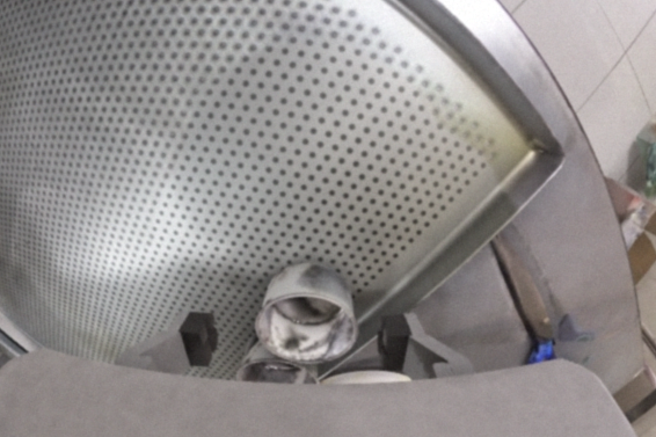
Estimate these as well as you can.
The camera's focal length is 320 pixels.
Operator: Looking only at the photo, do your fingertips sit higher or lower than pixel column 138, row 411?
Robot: higher
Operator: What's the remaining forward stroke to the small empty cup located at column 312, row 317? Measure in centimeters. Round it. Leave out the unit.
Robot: 2
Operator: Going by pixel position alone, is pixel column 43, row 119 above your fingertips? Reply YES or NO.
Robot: YES
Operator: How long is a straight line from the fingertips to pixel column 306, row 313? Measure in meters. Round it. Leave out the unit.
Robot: 0.02
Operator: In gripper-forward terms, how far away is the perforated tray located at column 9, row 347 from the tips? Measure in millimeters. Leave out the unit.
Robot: 36
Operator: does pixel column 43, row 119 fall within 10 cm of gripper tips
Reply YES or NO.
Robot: NO
